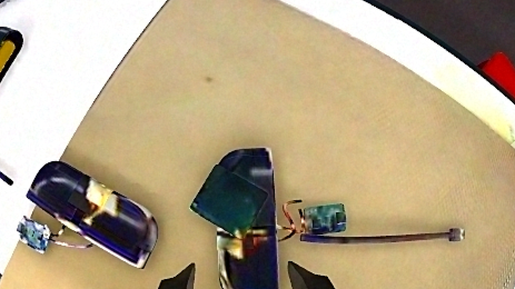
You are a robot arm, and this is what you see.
how far ahead along the gripper direction is the spot at column 151, row 243
No need to be exact. 2 cm.
move needed by the fingertips to reach the spot at column 118, row 183, gripper frame
No need to be exact. 9 cm left, 4 cm up, 4 cm forward.
You're trying to reach the spot at column 151, row 243. Move left or right? Left.
